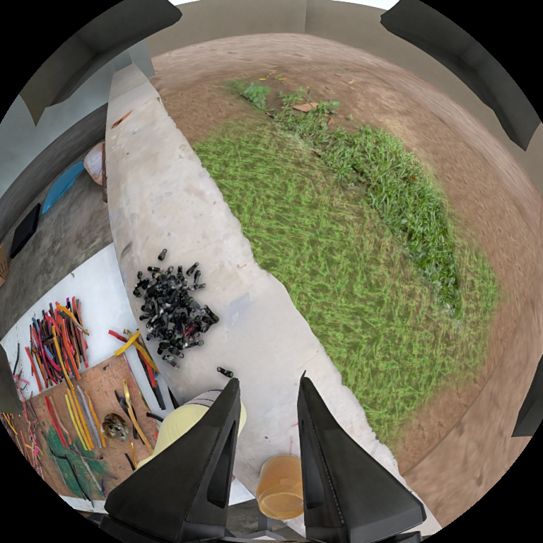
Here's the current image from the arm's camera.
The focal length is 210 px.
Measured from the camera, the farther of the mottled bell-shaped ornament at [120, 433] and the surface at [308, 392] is the mottled bell-shaped ornament at [120, 433].
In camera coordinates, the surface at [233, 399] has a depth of 71 millimetres.
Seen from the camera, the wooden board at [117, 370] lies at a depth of 304 millimetres.
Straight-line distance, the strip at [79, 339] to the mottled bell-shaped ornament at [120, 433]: 220 millimetres.
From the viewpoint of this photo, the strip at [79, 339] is 317 millimetres away.
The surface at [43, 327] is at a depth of 282 millimetres.
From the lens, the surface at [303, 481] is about 56 millimetres away.
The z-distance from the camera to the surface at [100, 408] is 271 millimetres.
